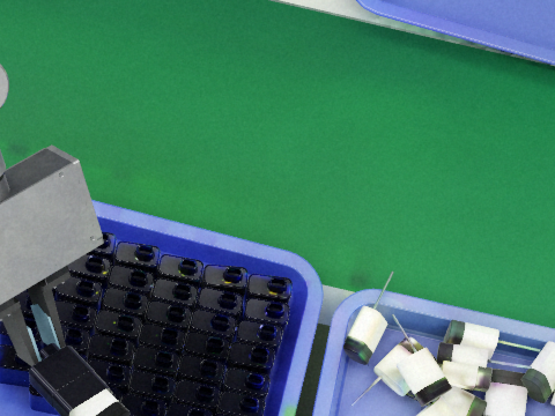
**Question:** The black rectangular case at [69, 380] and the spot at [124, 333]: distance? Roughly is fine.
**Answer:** 0.3 meters

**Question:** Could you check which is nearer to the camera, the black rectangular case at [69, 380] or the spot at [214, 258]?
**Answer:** The black rectangular case at [69, 380]

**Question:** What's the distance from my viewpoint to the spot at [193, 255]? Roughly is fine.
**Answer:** 2.0 meters

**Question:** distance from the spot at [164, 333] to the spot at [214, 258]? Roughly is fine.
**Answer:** 0.1 meters

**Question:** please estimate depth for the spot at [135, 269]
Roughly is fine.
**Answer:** 1.9 meters

